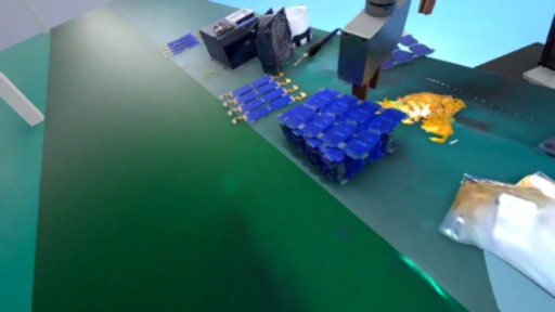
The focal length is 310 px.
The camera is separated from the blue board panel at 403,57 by 0.651 m.
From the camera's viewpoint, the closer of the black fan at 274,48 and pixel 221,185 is pixel 221,185.
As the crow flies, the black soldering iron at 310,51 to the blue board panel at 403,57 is 0.224 m.
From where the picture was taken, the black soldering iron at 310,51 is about 0.763 m away.
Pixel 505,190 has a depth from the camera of 0.361 m.
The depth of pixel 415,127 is 0.500 m.
